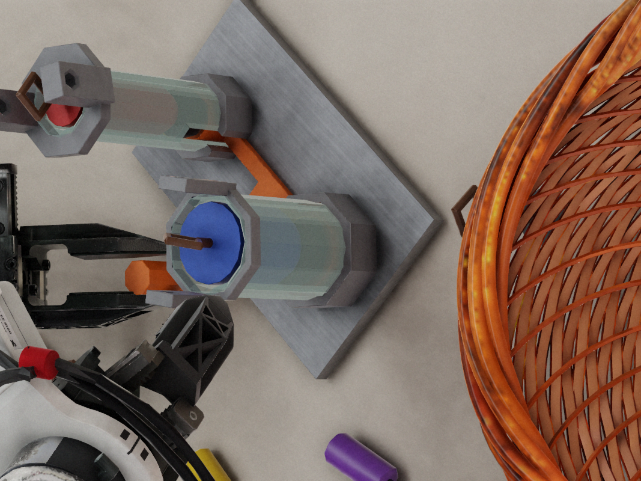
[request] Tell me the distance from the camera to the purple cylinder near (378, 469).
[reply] 116.1 cm.
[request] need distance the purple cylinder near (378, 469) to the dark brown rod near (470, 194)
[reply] 15.5 cm.
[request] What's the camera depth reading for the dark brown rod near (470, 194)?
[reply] 107.5 cm.
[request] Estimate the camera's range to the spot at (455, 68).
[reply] 116.0 cm.
